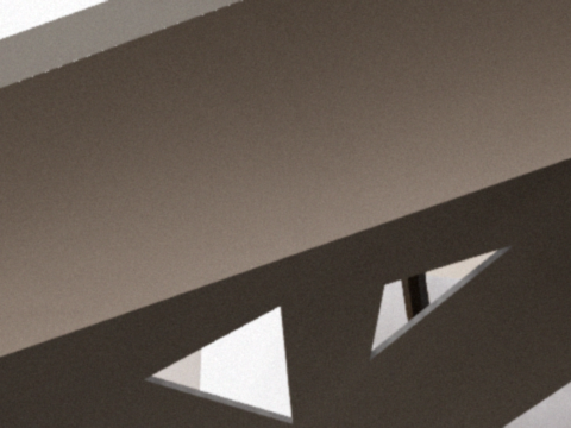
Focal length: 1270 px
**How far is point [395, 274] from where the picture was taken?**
20.6 cm

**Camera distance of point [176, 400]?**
20.8 cm

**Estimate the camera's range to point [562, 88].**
14.8 cm

